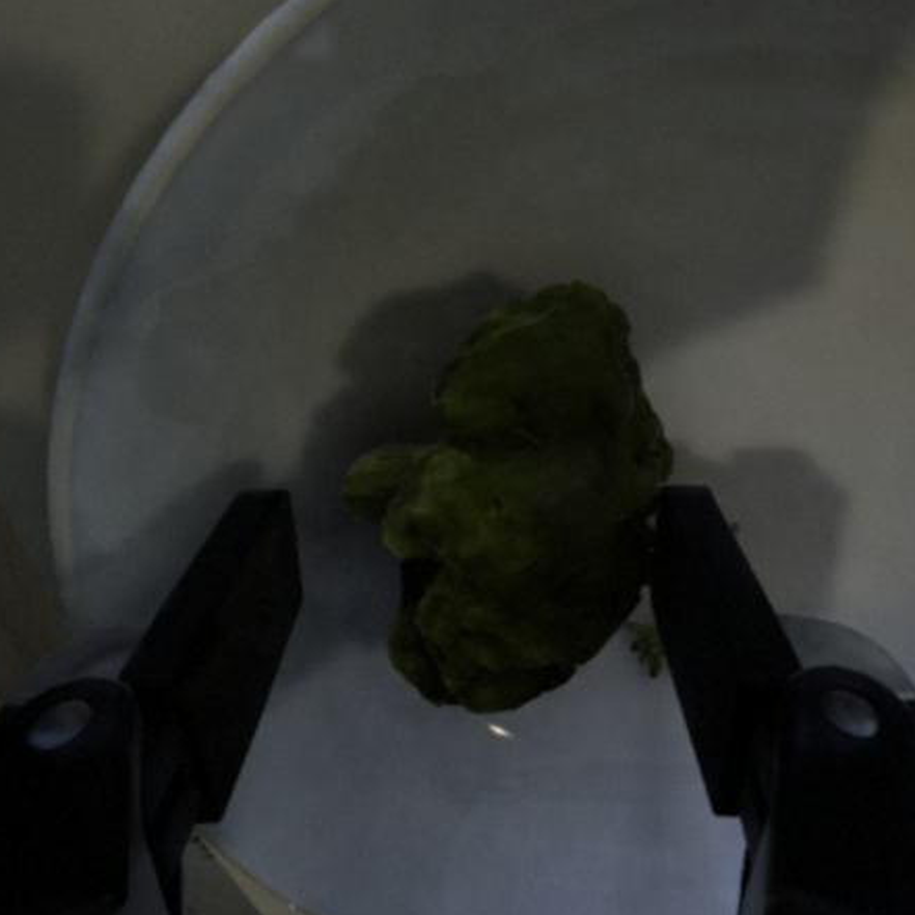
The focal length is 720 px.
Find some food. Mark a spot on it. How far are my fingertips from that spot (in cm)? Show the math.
Where the fingertips would meet: at (476, 527), depth ≈ 11.3 cm
Food: at (586, 459), depth ≈ 9.4 cm
Forward = object depth − fingertip depth = 9.4 − 11.3 = -1.9 cm
Right of the fingertips ≈ 1.5 cm
Down from the fingertips ≈ -1.2 cm
Distance = √(forward² + right² + down²) = √((-1.9)² + 1.5² + (-1.2)²) = 2.7 cm
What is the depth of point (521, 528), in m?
0.09
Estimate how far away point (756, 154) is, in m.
0.11
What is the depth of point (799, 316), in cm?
12.6
